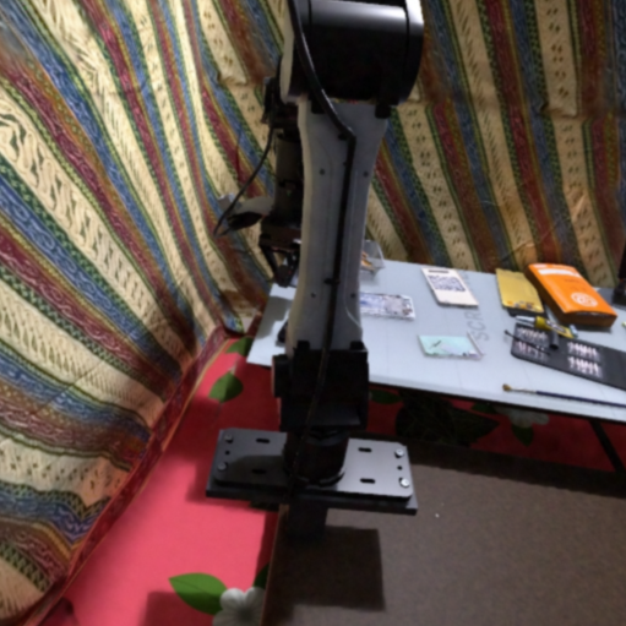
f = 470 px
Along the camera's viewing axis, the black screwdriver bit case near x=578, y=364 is 680 millimeters out.
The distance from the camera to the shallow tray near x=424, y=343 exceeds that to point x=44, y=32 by 323 millimeters.
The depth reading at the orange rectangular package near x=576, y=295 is 800 millimeters.
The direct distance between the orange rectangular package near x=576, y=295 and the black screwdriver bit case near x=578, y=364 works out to 168 millimeters.
